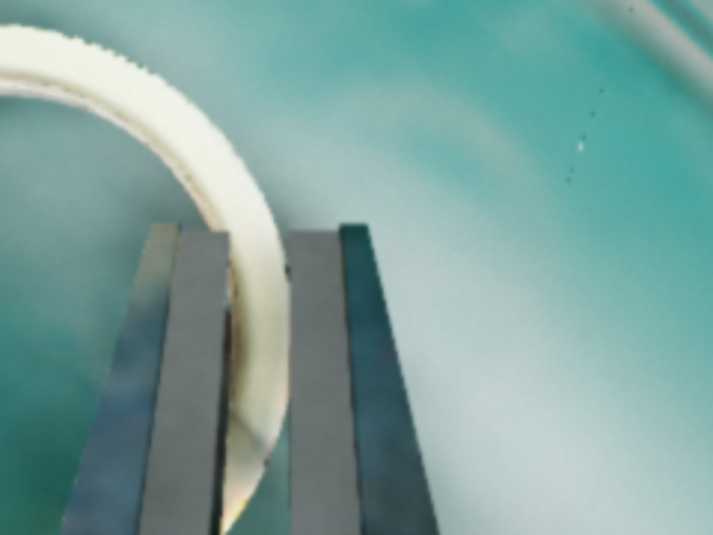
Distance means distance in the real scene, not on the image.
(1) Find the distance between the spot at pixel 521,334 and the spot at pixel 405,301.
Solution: 0.021 m
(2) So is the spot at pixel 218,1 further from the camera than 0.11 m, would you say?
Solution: yes
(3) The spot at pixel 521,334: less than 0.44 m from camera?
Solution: yes
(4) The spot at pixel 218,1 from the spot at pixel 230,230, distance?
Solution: 0.049 m
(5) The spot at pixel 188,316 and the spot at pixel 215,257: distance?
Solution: 0.014 m
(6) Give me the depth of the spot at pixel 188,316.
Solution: 0.151 m
